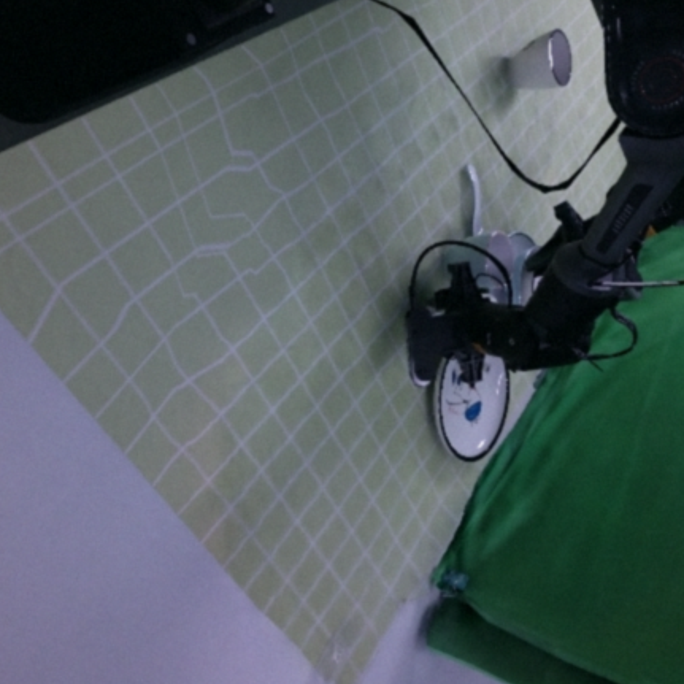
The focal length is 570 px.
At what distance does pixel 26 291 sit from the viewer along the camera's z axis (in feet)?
1.34

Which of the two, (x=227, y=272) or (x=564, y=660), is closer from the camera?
(x=227, y=272)

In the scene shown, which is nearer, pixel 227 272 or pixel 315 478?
pixel 227 272

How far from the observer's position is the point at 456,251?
751 millimetres

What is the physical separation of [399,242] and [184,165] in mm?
297

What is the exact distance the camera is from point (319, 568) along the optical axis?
62.8cm

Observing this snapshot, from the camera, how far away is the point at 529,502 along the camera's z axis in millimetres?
823

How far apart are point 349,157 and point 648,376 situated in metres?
0.61

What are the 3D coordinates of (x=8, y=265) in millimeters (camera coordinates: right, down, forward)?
(-235, -54, 400)

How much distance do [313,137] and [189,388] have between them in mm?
293

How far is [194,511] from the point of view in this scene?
512 mm

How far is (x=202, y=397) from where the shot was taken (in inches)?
20.28

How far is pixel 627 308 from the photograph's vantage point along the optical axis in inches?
43.72

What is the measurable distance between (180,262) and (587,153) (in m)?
0.91

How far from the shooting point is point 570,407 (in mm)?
941

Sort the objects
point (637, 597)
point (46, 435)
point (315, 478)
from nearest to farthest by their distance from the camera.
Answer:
1. point (46, 435)
2. point (315, 478)
3. point (637, 597)

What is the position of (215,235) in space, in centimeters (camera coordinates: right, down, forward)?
(-11.6, -9.7, 52.0)
